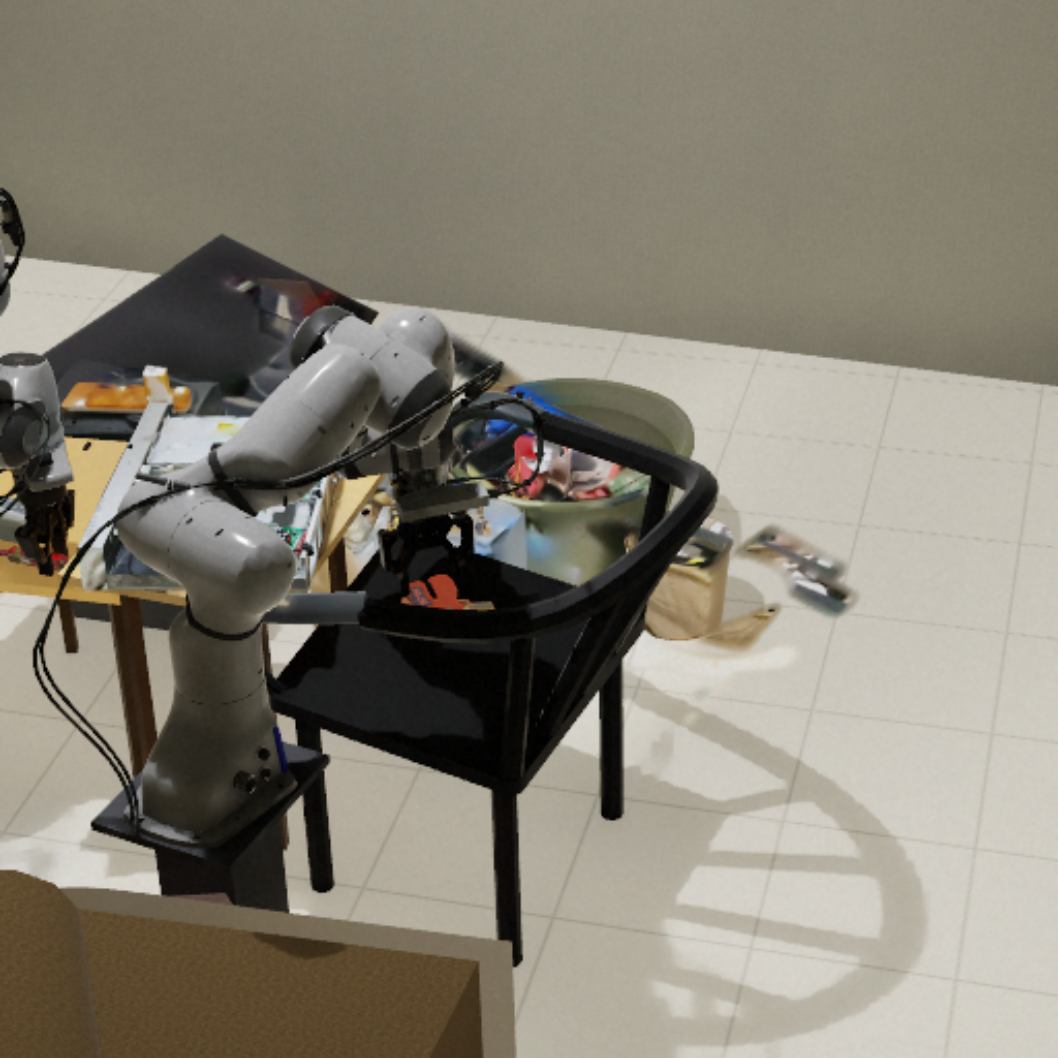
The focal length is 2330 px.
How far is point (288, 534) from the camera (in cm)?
338.1
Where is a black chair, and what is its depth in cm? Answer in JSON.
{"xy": [368, 676], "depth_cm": 330.9}
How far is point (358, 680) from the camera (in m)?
3.301
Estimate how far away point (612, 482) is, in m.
4.046
